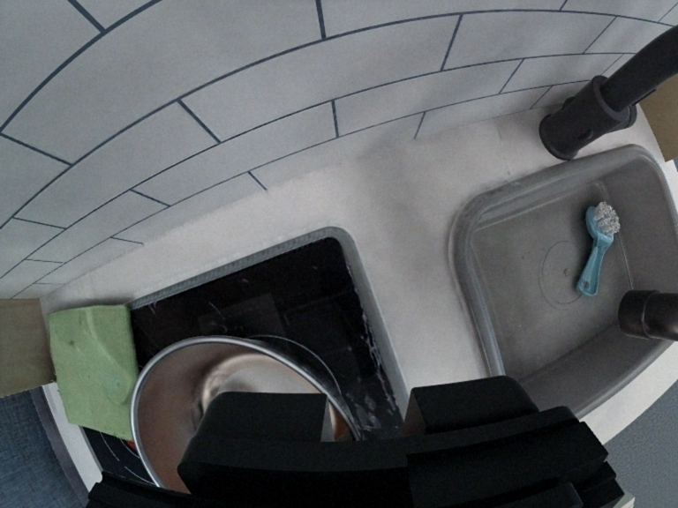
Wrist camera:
Q: Quick one: the blue utensil @ 595,223 or the green cloth @ 79,354, which is farther out from the camera?
A. the blue utensil B. the green cloth
A: A
Q: i need the depth for the surface at 590,365
A. 0.287 m B. 0.203 m
A: B
Q: how far the blue utensil @ 595,223 from the green cloth @ 79,354
A. 0.454 m B. 0.288 m
A: A
Q: What's the depth to the surface at 496,363?
A. 0.173 m B. 0.089 m
A: A
Q: The surface at 467,0 — depth?
A. 0.110 m B. 0.075 m
A: B
